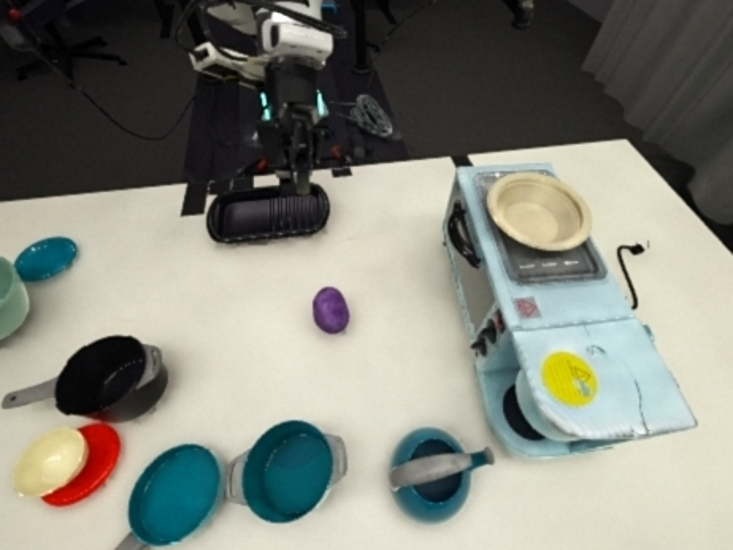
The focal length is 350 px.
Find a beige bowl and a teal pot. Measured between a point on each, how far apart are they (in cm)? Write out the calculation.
Beige bowl: at (541, 216), depth ~ 56.8 cm
Teal pot: at (284, 473), depth ~ 50.8 cm
Gap in the image plane ~ 55.4 cm
Depth gap = 56.8 - 50.8 = 6.0 cm
Total distance = sqrt(gap in the image plane**2 + depth gap**2) = sqrt(55.4**2 + 6.0**2) = 55.7 cm
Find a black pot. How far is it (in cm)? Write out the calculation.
Location: (134, 389)
Opposite edges: (82, 416), (92, 342)
Span in pixels = sqrt((92 - 82)**2 + (416 - 342)**2) = 75 px
Real span ~ 10.3 cm
Distance = focal length * real span / span in pixels = 350 * 10.3 / 75 = 48.1 cm
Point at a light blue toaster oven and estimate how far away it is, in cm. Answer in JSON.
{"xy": [591, 344], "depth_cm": 43.2}
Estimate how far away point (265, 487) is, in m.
0.496
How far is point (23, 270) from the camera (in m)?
0.662
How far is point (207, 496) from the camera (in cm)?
48.5
